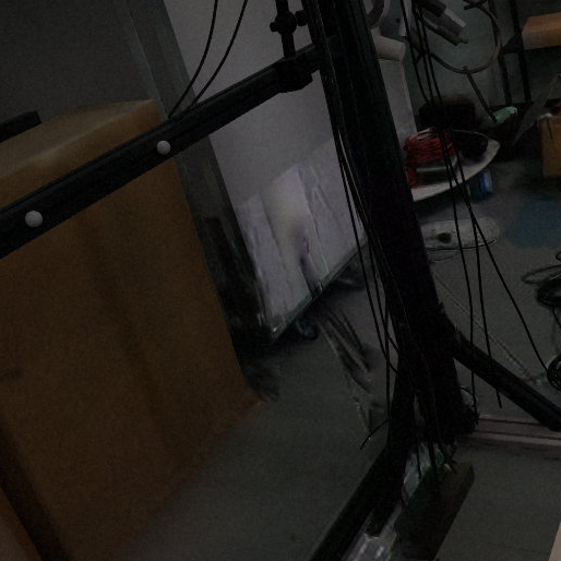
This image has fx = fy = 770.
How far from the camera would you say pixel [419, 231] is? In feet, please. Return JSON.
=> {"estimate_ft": 5.7}
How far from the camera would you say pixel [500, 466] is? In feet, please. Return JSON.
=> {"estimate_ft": 5.7}
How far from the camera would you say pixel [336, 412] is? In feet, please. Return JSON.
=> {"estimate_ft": 7.0}
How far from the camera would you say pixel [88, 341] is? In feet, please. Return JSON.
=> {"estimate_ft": 6.1}
